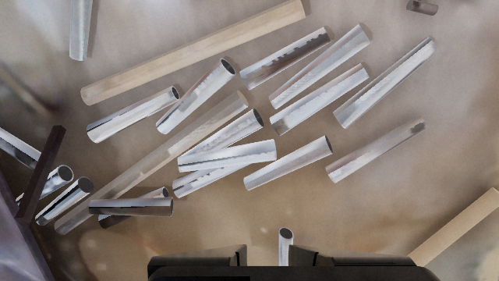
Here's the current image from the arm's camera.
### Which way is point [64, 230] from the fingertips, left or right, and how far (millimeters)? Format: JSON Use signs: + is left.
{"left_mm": 95}

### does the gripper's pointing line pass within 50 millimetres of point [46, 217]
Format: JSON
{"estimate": false}

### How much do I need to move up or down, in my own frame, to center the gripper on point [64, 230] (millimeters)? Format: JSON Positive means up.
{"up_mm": 10}

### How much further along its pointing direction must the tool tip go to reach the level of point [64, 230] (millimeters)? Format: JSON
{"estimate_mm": 9}

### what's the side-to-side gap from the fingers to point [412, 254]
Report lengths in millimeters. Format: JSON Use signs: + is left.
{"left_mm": -69}

